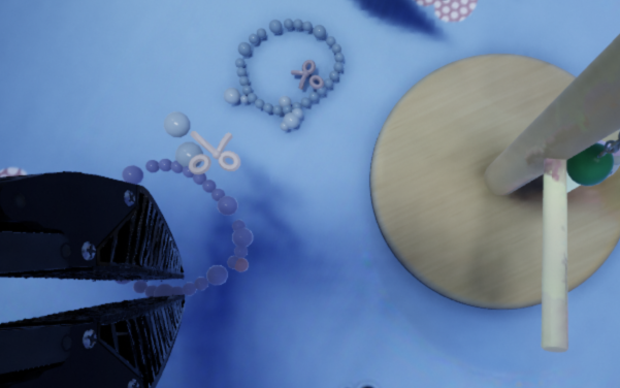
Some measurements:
Please compute the straight-line distance between the lilac bracelet @ <193, 153> and the wooden display tree @ <469, 199>. Reply in plain English.
=> distance from the lilac bracelet @ <193, 153> to the wooden display tree @ <469, 199> is roughly 0.146 m
Depth estimate for the lilac bracelet @ <193, 153>, please. Reply in plain English.
=> The z-distance from the camera to the lilac bracelet @ <193, 153> is 0.201 m.
How far is the wooden display tree @ <469, 199> from where the picture was taken? Reply in plain English.
=> The wooden display tree @ <469, 199> appears at a camera distance of 0.262 m.
Can you tell if the green charm keychain @ <599, 165> is more than 0.3 m away from the camera? True or false?
=> false
Depth-wise, which is further back, the surface at <609, 46> or the blue-grey beaded bracelet @ <293, 112>? Reply in plain English.
=> Of the two, the surface at <609, 46> and the blue-grey beaded bracelet @ <293, 112>, the farther is the blue-grey beaded bracelet @ <293, 112>.
